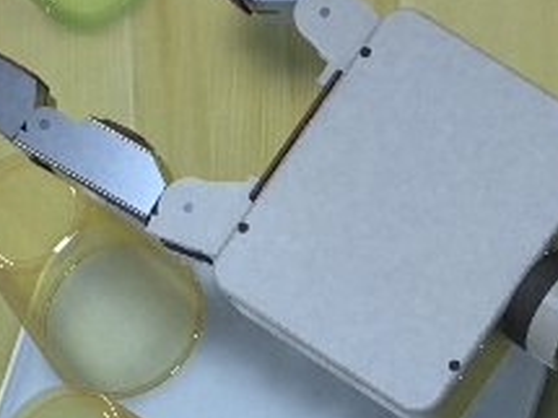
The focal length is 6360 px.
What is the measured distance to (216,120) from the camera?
3088 mm

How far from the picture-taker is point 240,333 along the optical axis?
3030 millimetres

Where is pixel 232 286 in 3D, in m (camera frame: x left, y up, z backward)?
(0.021, -0.035, -2.830)

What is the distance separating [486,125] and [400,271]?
0.075m

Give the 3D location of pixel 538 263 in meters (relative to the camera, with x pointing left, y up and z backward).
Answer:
(-0.114, -0.024, -2.796)

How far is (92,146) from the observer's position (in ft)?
9.409

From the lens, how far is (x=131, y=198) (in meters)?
2.856

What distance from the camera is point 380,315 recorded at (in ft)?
9.216

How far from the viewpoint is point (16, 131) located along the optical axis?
288.1 centimetres

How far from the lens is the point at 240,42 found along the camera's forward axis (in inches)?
122.12

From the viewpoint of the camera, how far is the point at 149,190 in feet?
9.367

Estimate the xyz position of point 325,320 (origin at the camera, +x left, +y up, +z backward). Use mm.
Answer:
(-21, -49, -2815)

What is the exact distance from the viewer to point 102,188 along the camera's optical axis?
286.1 cm

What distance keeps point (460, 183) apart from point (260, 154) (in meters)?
0.271
